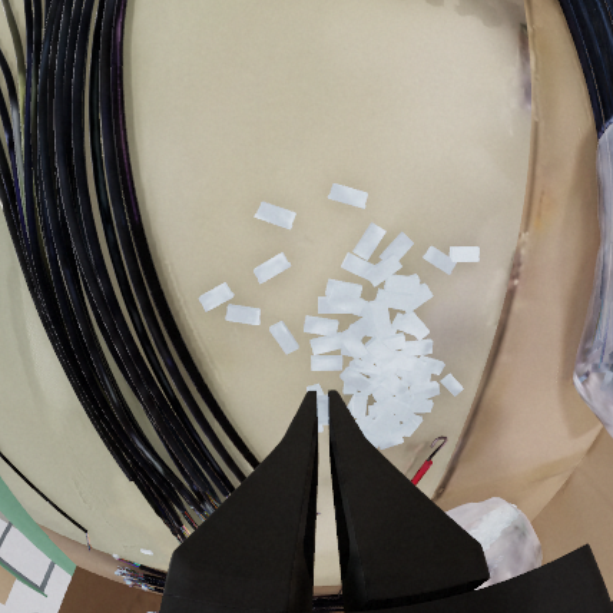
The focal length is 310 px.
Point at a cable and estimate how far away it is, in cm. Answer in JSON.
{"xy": [239, 444], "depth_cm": 15.0}
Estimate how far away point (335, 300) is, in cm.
12.1
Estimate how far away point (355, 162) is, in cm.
10.8
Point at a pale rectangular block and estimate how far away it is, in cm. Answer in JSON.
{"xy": [312, 327], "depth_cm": 12.8}
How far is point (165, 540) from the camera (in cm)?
21.2
